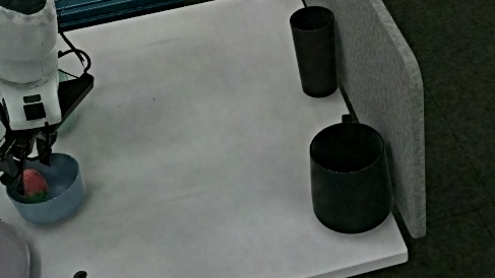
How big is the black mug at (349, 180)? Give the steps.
Real span ≈ 17.8 cm
Opposite edges: (342, 114), (356, 234)
Span in pixels = sqrt((356 - 342)^2 + (234 - 114)^2) = 121 px
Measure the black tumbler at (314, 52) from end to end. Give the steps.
Real span ≈ 16.2 cm
Opposite edges: (310, 6), (318, 98)
Span in pixels = sqrt((318 - 310)^2 + (98 - 6)^2) = 92 px
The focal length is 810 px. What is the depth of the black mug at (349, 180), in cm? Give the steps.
Distance from the camera = focal length * real span / span in pixels = 810 * 17.8 / 121 = 119.2 cm
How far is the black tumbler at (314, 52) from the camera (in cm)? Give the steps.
Distance from the camera = focal length * real span / span in pixels = 810 * 16.2 / 92 = 142.6 cm
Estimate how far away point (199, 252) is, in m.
1.178
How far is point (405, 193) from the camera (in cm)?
113.0
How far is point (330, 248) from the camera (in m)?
1.161
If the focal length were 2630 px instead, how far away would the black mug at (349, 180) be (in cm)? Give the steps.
Distance from the camera = focal length * real span / span in pixels = 2630 * 17.8 / 121 = 386.9 cm
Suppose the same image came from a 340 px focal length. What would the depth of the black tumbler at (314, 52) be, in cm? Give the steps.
Distance from the camera = focal length * real span / span in pixels = 340 * 16.2 / 92 = 59.9 cm
